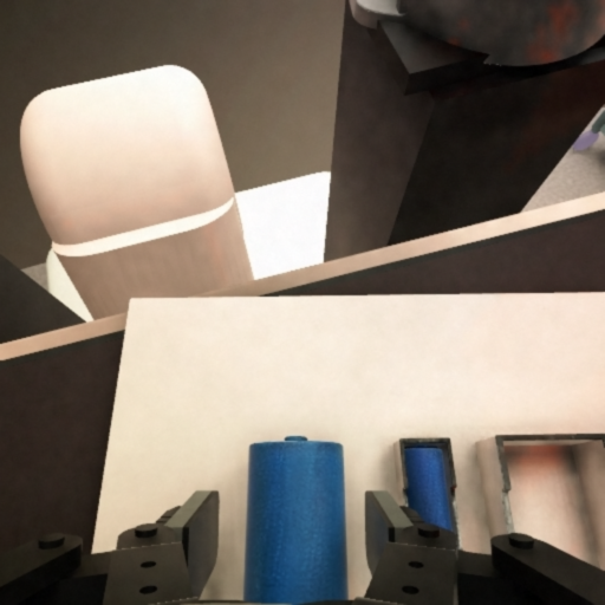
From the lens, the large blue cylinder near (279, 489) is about 137 mm away.
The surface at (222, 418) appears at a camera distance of 176 mm.
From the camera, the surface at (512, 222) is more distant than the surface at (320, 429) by 47 mm.
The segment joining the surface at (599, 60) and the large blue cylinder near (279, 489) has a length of 302 mm.
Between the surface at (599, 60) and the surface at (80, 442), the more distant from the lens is the surface at (599, 60).
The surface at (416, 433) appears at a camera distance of 173 mm.
